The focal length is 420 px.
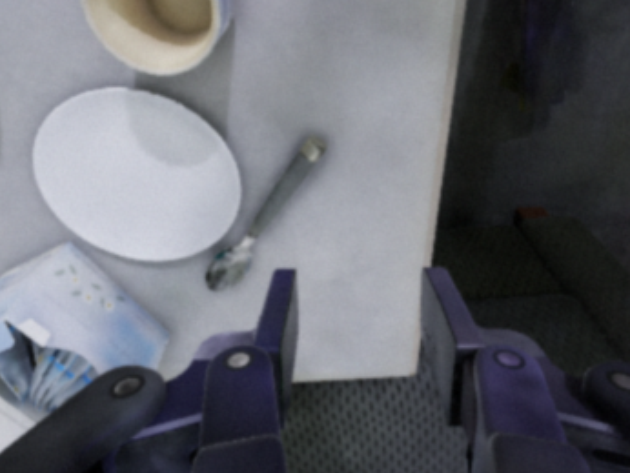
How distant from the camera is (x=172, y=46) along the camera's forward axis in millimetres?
227

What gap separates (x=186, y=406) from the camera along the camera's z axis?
8.2cm

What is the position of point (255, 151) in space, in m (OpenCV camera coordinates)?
(-0.042, -0.065, 0.303)

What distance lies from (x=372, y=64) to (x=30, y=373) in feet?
1.134

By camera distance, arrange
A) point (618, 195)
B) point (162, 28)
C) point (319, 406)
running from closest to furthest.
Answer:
point (162, 28), point (319, 406), point (618, 195)

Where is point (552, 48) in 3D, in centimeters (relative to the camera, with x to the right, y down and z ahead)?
(36.9, -29.4, 59.2)

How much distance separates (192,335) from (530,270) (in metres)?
0.554

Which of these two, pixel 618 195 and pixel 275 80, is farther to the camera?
pixel 618 195

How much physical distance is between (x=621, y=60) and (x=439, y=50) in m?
0.652

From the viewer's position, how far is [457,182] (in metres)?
0.828

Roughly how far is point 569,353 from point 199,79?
21.62 inches

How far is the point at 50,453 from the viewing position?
6.8 cm

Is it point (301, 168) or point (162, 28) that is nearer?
point (162, 28)

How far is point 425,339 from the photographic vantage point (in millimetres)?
123

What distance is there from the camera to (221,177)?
11.97 inches

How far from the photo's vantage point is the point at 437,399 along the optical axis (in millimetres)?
534

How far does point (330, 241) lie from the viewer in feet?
1.163
